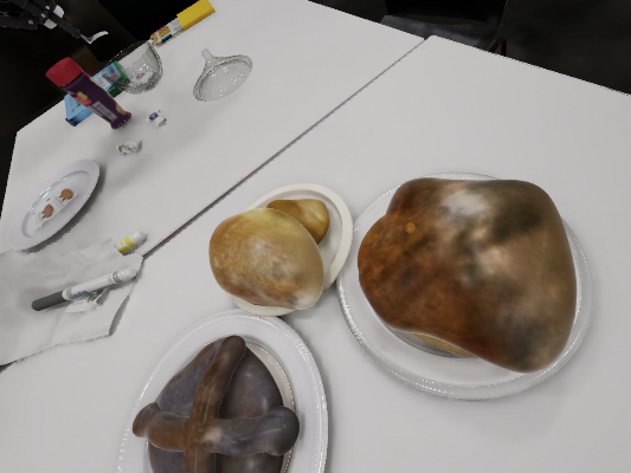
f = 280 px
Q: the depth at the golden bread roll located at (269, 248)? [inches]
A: roughly 8.4 in
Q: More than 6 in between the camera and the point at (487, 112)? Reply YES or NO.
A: YES
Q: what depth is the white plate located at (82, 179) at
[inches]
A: roughly 21.7 in
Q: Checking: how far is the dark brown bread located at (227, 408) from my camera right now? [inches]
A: roughly 8.5 in
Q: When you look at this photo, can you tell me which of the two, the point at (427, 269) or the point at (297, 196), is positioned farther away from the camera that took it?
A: the point at (297, 196)
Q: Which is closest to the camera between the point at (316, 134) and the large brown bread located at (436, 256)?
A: the large brown bread located at (436, 256)
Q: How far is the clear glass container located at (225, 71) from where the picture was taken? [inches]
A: roughly 20.0 in
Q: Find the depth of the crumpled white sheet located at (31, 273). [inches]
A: roughly 15.5 in
